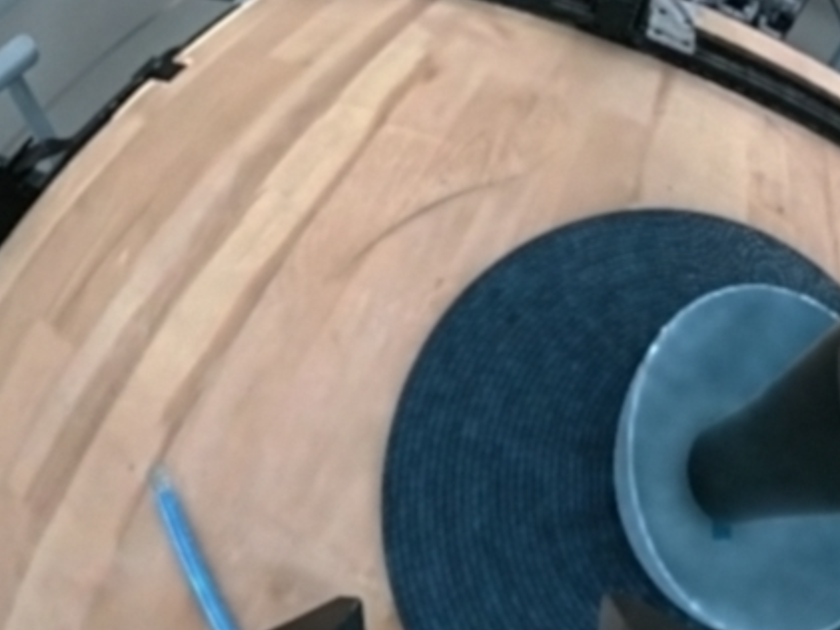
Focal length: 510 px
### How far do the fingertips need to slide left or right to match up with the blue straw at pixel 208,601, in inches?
Best guess: 5.1 in to the left.

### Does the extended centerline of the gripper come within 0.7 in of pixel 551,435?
No.

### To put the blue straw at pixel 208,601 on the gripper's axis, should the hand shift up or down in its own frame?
It's down.

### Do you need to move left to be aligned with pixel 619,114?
No.

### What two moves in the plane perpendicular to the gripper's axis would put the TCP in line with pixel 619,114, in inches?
Go 4.3 in to the right and 8.5 in up.

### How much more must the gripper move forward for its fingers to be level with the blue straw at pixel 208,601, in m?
Roughly 0.108 m ahead of the tips.

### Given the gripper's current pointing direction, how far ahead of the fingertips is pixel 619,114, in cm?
30.2 cm.

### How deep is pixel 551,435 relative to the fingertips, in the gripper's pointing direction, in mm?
Roughly 173 mm ahead of the tips.

